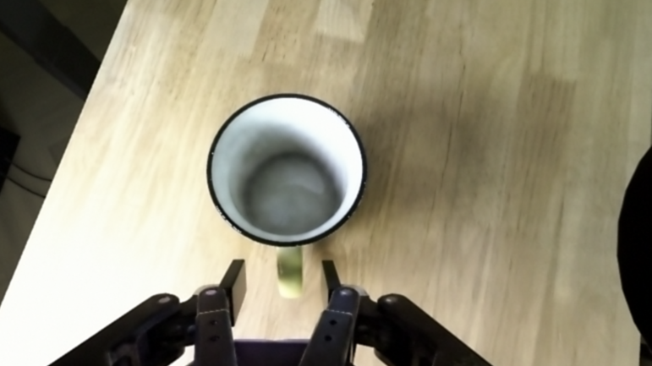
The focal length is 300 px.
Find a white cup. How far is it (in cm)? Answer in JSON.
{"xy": [284, 152], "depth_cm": 25.7}
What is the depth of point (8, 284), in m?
0.93
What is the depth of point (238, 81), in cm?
28.5
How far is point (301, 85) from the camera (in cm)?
28.3
